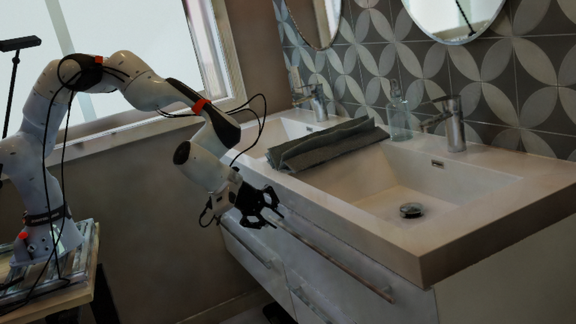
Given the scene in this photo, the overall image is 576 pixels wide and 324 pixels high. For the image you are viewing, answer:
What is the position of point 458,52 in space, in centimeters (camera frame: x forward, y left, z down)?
(136.0, -45.6, -29.2)

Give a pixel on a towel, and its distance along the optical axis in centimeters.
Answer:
(329, 141), 157.8 centimeters

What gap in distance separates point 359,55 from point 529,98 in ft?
2.31

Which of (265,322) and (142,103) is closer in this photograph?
(142,103)

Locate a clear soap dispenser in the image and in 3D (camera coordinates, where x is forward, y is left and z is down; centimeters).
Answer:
(401, 113), at (153.3, -34.3, -14.6)

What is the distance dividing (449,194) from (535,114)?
0.30m

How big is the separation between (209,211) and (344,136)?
0.94 metres

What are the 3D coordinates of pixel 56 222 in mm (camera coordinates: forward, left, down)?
(1554, 707, 185)

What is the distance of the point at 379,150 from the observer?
1.61 metres

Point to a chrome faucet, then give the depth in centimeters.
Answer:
(454, 100), 133.1 centimeters

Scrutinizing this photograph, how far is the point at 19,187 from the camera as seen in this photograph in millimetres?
1503

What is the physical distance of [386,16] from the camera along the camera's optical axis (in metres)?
1.58

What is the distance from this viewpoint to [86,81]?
4.443 ft

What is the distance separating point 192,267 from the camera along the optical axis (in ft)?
7.68

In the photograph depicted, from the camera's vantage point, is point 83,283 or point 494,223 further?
point 83,283

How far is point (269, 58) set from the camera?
2.32m

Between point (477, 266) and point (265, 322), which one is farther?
point (265, 322)

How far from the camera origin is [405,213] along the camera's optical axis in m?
1.35

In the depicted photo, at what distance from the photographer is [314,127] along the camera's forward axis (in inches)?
78.82

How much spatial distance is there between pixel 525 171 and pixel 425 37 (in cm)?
50.1

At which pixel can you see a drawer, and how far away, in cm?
(261, 257), 187.7 cm
